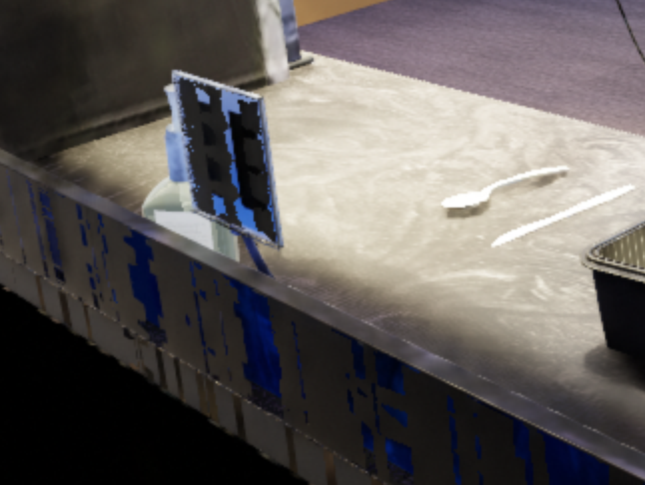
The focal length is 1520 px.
Relative to the camera, the spot at column 52, row 316 sits at a depth of 142 cm.
The spot at column 516, row 456 lies at roughly 91 cm from the camera.
Comparing the spot at column 148, row 310 and the spot at column 404, row 392, the smaller distance from the camera belongs to the spot at column 404, row 392.
From the lens, the spot at column 490, row 232 is about 139 cm away.
Looking through the camera, the spot at column 398, row 206 is about 148 cm away.
The spot at column 278, row 468 has a depth from the camera of 114 cm.
